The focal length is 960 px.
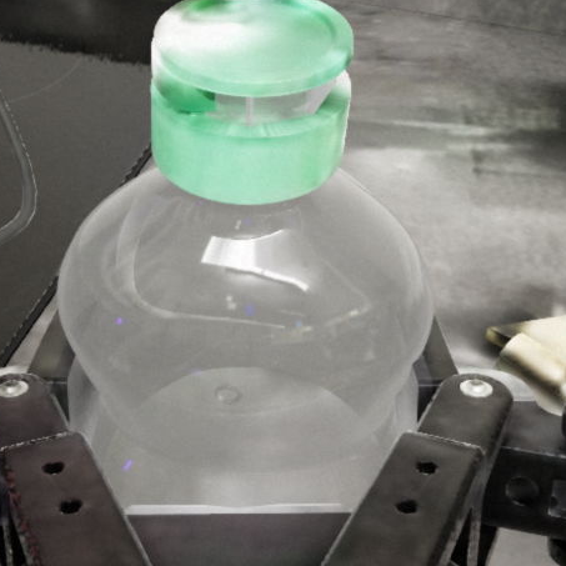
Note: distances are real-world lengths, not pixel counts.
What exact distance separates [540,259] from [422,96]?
0.17 meters

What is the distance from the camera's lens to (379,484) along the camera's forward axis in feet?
0.40

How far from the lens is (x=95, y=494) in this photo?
0.12 m

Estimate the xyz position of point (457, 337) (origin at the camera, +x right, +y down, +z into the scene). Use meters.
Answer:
(0.085, 0.027, 0.471)

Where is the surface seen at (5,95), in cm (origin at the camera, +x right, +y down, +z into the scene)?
(-17.7, -12.0, 60.6)

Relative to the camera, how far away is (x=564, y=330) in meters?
0.46

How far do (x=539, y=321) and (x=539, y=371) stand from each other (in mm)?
49

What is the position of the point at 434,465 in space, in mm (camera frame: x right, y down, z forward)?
(19, 23, 125)

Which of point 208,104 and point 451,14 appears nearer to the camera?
point 208,104

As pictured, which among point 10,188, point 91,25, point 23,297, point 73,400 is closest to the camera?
point 73,400

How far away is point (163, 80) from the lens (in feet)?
0.44

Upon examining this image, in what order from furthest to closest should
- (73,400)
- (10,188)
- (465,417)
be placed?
(10,188), (73,400), (465,417)

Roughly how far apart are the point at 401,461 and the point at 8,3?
0.66 m

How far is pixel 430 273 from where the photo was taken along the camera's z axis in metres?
0.51

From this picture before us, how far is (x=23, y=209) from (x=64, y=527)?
16.7 centimetres

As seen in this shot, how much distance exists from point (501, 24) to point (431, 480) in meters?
0.65

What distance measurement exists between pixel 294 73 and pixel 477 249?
40.7cm

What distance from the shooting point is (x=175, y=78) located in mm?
131

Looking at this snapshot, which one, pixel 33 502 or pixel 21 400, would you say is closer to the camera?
pixel 33 502

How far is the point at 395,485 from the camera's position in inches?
4.74

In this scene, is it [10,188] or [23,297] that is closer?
[23,297]

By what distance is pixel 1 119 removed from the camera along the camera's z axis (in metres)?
0.27

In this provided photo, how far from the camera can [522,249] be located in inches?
20.63
